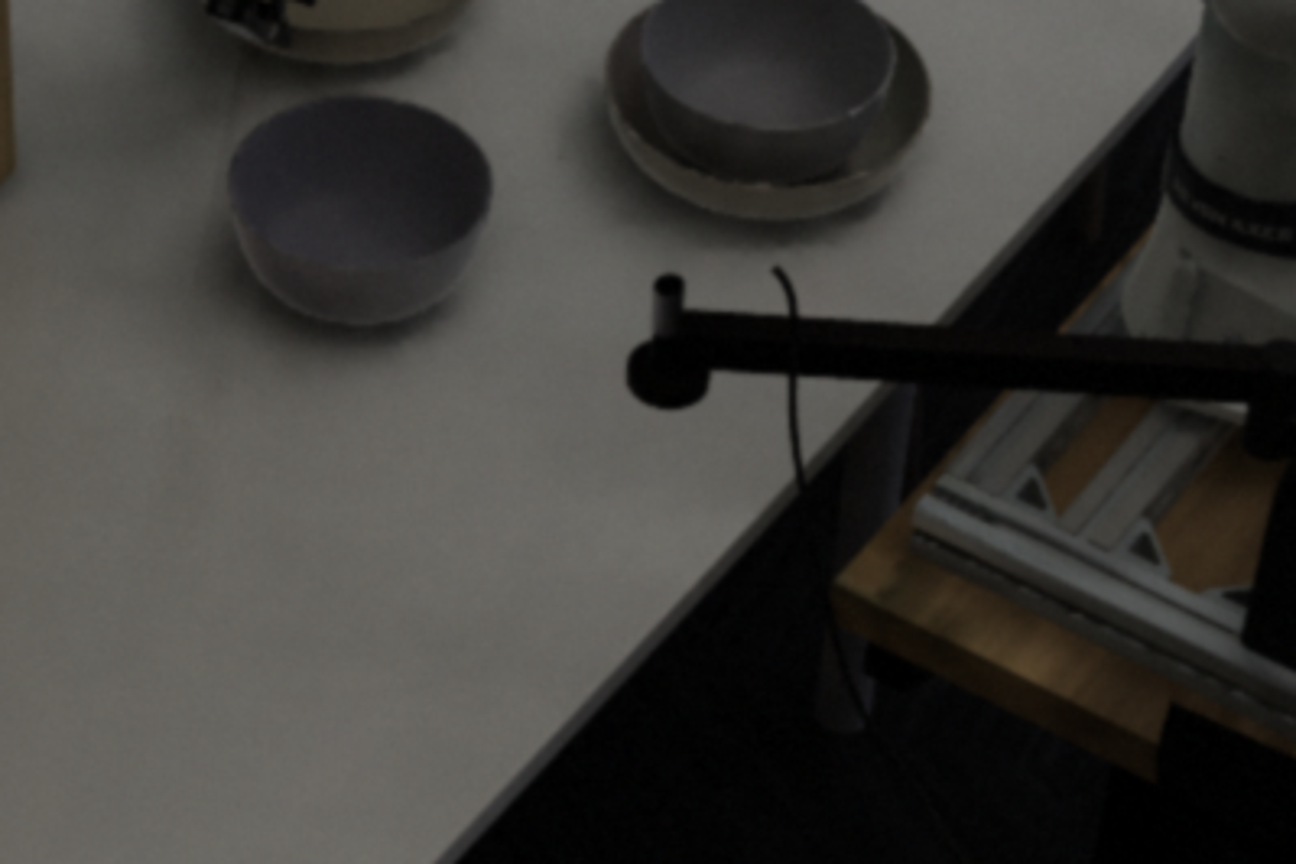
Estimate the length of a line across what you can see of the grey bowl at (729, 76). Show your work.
Actual span ≈ 17.0 cm
Opposite edges: (643, 76), (893, 76)
Span in pixels = 893 - 643 = 250 px
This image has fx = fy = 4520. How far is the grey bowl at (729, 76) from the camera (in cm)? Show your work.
Distance from the camera = focal length × actual span / span in pixels = 4520 × 17.0 / 250 = 307.4 cm
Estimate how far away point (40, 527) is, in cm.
273.0
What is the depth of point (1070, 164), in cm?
301.8
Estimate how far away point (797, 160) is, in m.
2.936
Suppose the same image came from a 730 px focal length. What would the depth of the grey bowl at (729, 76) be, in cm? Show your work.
Distance from the camera = focal length × actual span / span in pixels = 730 × 17.0 / 250 = 49.6 cm
